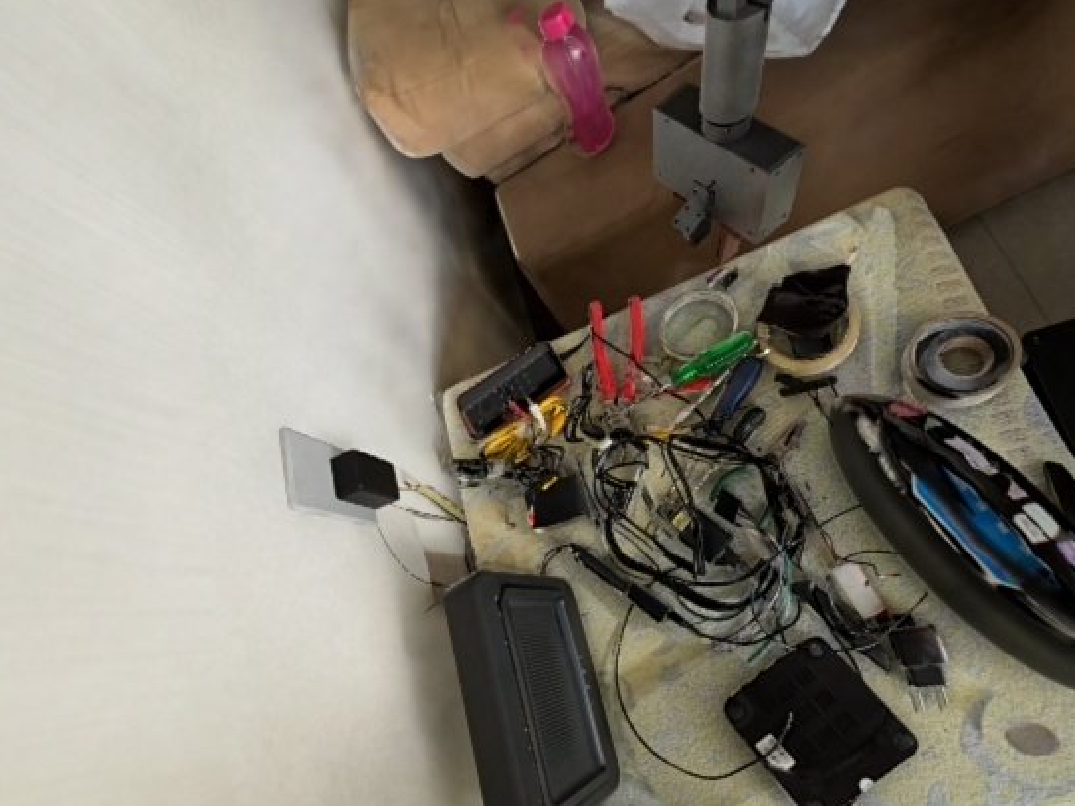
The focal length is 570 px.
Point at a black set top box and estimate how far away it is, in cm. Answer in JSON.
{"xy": [872, 739], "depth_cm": 53.2}
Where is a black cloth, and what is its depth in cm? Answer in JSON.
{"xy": [804, 313], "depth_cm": 63.4}
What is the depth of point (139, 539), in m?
0.361
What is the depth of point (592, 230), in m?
0.994
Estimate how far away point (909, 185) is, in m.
1.121
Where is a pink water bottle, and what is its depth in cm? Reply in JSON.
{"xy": [583, 92], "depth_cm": 89.3}
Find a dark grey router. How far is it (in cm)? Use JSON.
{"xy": [551, 707], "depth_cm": 55.5}
